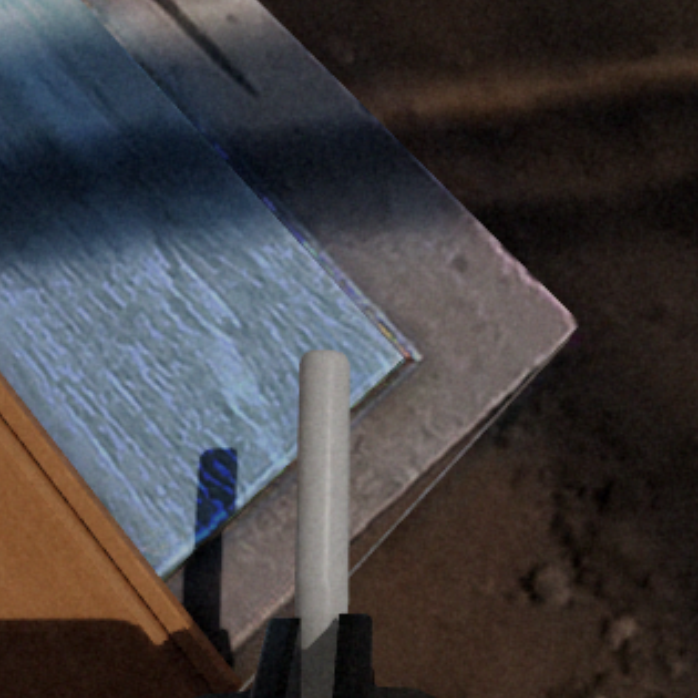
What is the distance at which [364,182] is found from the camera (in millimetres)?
283

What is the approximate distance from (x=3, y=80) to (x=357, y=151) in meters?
0.129

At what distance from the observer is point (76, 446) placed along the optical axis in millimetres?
258

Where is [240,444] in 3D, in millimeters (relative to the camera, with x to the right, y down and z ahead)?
(-36, 35, 250)

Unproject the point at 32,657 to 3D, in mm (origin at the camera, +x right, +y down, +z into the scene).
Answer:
(-106, 104, 237)

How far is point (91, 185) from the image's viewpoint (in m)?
0.279

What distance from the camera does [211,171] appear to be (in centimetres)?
27.3

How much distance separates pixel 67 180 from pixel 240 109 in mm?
67

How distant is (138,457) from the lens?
25.4 centimetres

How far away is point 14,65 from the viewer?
293 millimetres

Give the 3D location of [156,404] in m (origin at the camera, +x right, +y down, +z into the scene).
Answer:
(-0.066, 0.022, 0.257)

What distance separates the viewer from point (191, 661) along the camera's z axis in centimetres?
22.9

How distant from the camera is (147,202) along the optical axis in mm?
274

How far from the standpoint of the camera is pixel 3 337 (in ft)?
0.890
